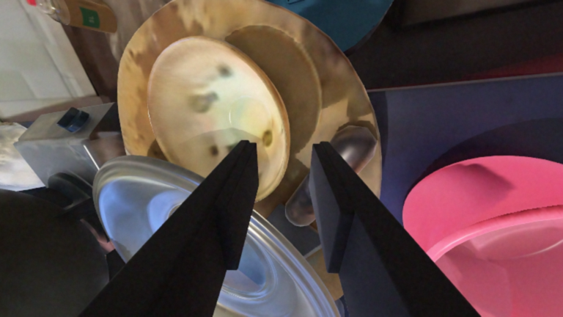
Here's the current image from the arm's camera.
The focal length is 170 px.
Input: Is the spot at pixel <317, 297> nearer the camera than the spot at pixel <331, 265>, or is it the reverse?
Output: The spot at pixel <331, 265>
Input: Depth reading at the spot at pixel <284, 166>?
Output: 10 cm
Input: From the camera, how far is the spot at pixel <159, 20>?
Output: 16 cm
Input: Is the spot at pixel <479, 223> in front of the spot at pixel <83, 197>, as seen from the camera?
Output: Yes
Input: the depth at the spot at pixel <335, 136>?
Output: 13 cm
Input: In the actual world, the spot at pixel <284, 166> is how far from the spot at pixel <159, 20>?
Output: 19 cm
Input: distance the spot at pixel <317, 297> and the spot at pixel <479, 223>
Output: 12 cm
